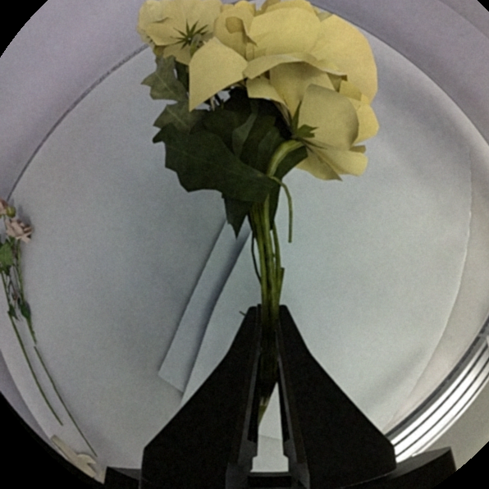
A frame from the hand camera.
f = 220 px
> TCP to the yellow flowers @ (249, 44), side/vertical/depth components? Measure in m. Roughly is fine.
left by 0.01, then up by 0.11, then forward by 0.02
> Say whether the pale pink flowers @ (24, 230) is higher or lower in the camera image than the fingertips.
Higher.
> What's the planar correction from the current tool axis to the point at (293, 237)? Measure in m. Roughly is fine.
right by 0.02, then down by 0.02
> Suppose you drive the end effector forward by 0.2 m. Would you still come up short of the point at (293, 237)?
No.
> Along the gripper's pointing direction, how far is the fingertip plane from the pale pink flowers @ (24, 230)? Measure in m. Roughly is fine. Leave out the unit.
0.10
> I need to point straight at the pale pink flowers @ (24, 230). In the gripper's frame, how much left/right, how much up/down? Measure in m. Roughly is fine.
left by 0.39, then down by 0.02
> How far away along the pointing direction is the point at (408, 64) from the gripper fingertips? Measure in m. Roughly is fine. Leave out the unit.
0.28
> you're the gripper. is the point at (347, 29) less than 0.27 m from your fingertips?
Yes.
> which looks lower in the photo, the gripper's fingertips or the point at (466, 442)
The point at (466, 442).
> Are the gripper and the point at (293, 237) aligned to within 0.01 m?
No.
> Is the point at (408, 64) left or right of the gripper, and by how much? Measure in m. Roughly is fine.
right by 0.25
